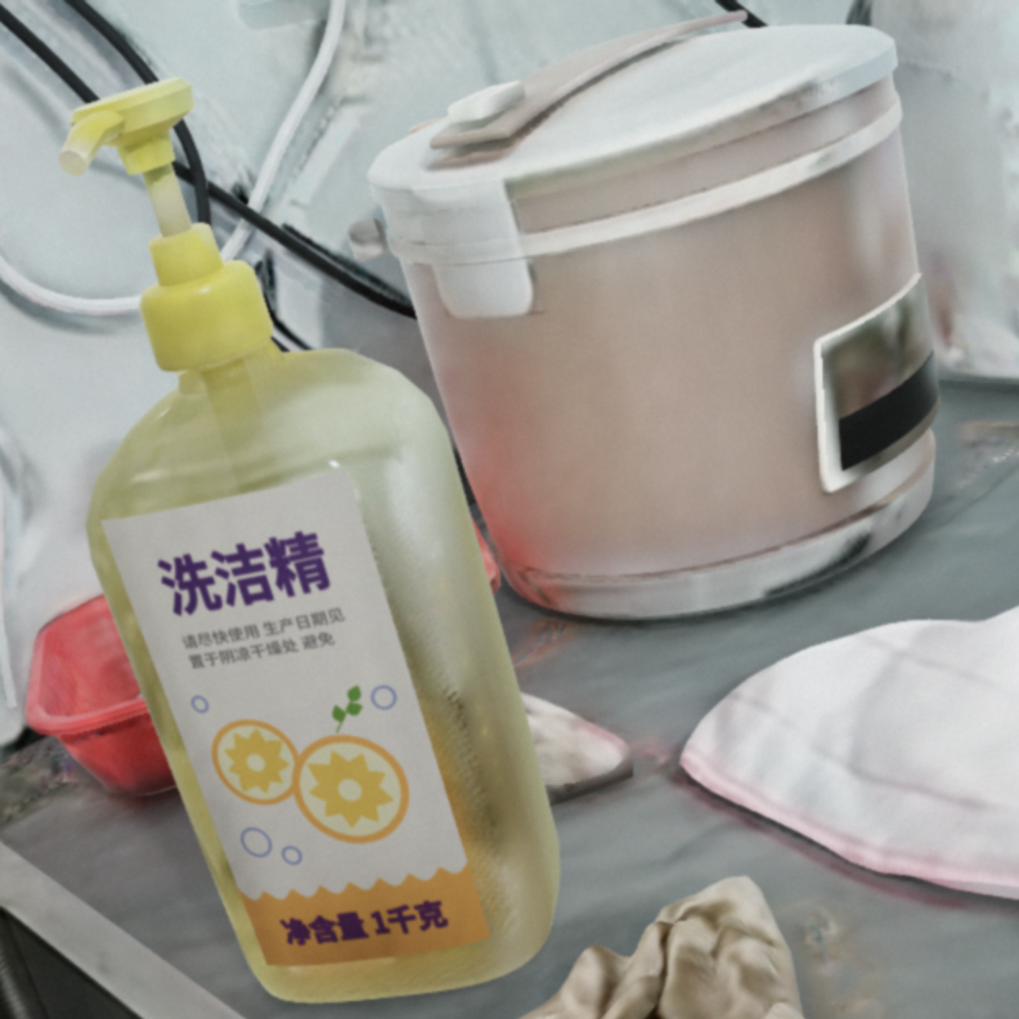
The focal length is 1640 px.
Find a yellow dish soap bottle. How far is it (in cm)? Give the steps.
Location: (290, 738)
Edge pixels: (230, 358), (408, 994)
Size in the image = √((408 - 230)² + (994 - 358)²) = 660 px
Actual size ≈ 20.7 cm
Depth = focal length · actual size / size in the image = 1640 · 20.7 / 660 = 51.4 cm
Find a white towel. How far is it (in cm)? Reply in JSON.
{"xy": [956, 733], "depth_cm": 54.9}
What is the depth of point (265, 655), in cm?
47.8
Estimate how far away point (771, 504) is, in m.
0.692
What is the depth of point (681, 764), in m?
0.606
